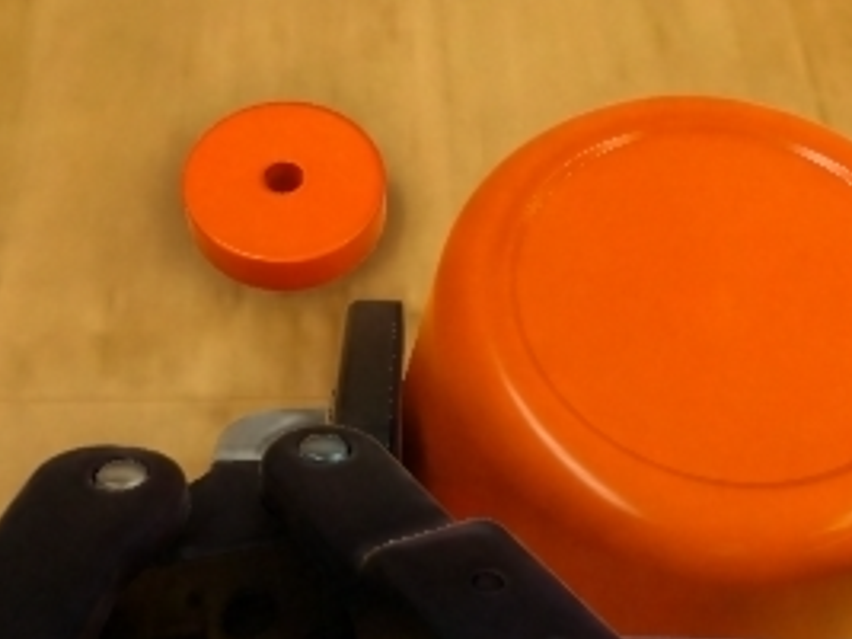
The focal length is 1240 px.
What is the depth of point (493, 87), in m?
0.25
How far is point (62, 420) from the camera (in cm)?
20.9
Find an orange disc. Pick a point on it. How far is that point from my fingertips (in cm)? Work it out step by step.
Where the fingertips would meet: at (634, 354), depth ≈ 16.9 cm
Orange disc: at (307, 164), depth ≈ 22.4 cm
Ahead = object depth − fingertip depth = 22.4 − 16.9 = 5.5 cm
Right of the fingertips ≈ -4.9 cm
Down from the fingertips ≈ -3.4 cm
Straight-line distance = √(ahead² + right² + down²) = √(5.5² + (-4.9)² + (-3.4)²) = 8.1 cm
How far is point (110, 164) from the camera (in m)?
0.24
